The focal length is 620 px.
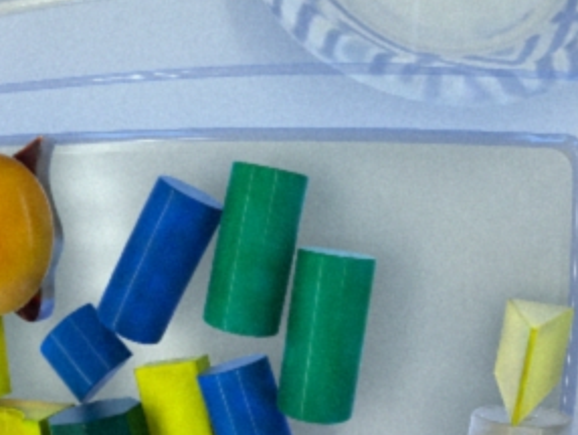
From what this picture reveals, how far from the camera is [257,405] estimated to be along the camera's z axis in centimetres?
21.5

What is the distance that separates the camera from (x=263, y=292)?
0.702ft

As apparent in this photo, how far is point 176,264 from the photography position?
223 millimetres

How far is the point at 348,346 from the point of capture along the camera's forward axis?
208mm

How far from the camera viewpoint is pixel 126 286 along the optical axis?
0.223m

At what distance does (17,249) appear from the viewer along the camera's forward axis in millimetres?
237

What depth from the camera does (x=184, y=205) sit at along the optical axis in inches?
8.60

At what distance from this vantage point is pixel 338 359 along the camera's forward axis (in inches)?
8.14
